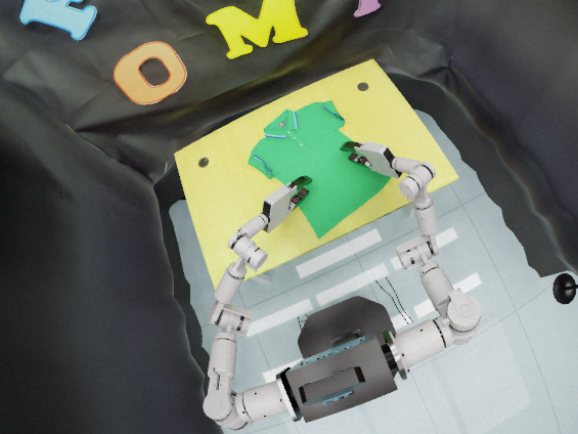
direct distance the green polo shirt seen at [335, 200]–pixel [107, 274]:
100 cm
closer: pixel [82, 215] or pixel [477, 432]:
pixel [82, 215]
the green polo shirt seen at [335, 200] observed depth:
138 cm
